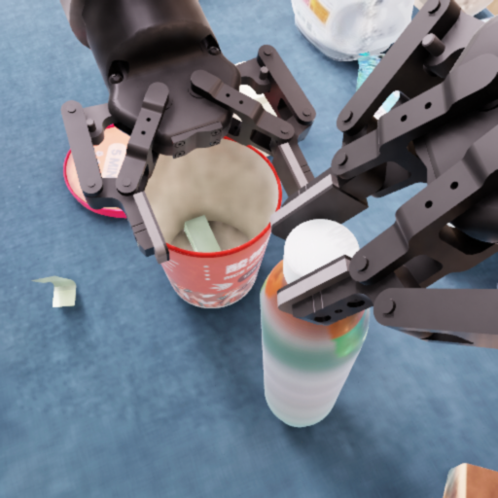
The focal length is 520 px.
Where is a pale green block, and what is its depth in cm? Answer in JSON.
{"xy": [196, 228], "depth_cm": 47.0}
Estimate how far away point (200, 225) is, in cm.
47.2
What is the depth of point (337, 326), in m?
0.23
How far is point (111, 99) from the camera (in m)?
0.30
